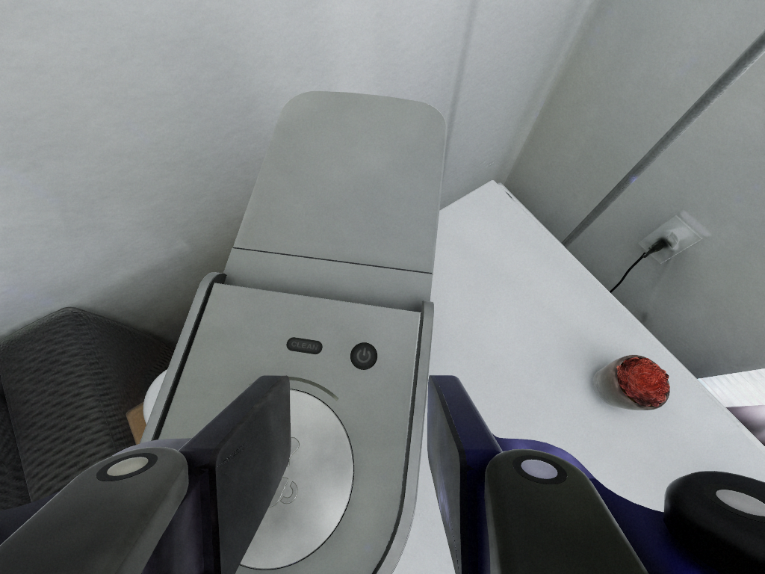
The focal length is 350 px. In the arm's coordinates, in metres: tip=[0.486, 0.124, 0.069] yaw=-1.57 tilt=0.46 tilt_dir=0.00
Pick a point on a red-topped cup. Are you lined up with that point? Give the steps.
Red-topped cup: at (653, 389)
Spot straight below the gripper: (368, 420)
Gap right in the image ≈ 0.296 m
Gap up in the image ≈ 0.035 m
Image right, in the arm's axes = (cos(yaw), sin(yaw)) = (cos(-1.57), sin(-1.57)) = (0.001, -1.000)
Image up, in the arm's axes = (-sin(yaw), cos(yaw)) = (1.000, 0.001)
Move = gap right * image right + gap up * image up = 0.296 * (0.001, -1.000) + 0.035 * (1.000, 0.001) = (0.035, -0.296) m
Target = tip + move = (0.486, 0.124) + (0.035, -0.296) = (0.521, -0.172) m
Distance to move = sqrt(0.035^2 + (-0.296)^2) = 0.298 m
Lined up (within 0.02 m)? 0.298 >= 0.02, so no
